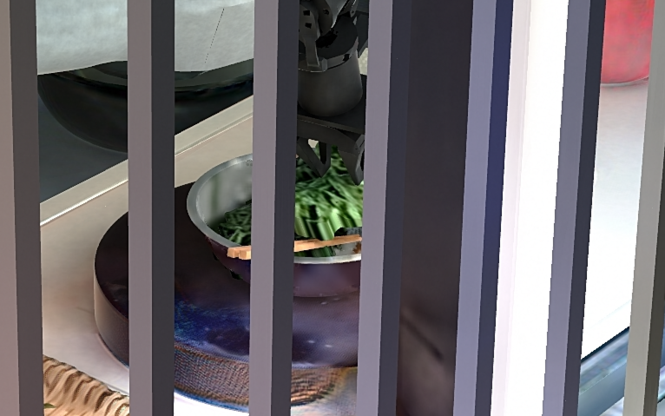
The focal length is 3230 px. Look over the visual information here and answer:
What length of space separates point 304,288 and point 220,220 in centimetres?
14.5

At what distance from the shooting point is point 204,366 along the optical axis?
9.006 ft

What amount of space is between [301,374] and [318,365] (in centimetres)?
1.6

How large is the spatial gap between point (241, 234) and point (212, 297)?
0.077 metres

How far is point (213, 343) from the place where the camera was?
9.043 feet

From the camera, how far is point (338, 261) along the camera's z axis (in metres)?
2.765

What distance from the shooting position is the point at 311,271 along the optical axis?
2778 mm

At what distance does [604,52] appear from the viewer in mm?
3315

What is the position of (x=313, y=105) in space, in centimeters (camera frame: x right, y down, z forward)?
(-1.6, -8.8, 278.2)

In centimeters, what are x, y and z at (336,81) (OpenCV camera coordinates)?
(0.3, -10.8, 276.1)

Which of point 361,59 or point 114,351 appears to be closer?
point 114,351

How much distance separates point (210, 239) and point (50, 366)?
18.3 centimetres

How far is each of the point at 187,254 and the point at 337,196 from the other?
0.150 m

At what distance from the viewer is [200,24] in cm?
264.4

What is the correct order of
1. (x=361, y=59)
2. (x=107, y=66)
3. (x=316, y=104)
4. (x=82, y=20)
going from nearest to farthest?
(x=82, y=20), (x=316, y=104), (x=361, y=59), (x=107, y=66)

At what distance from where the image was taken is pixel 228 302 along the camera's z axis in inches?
111.02

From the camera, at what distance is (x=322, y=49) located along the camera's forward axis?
2.750 metres

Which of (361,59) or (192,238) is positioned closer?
(192,238)

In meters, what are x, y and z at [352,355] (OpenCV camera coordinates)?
(0.017, 0.125, 2.744)

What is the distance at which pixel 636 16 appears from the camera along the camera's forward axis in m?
3.299

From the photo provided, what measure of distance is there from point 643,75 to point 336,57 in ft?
2.251

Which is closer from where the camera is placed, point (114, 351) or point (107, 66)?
point (114, 351)

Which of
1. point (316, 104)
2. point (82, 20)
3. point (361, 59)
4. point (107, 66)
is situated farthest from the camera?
point (107, 66)
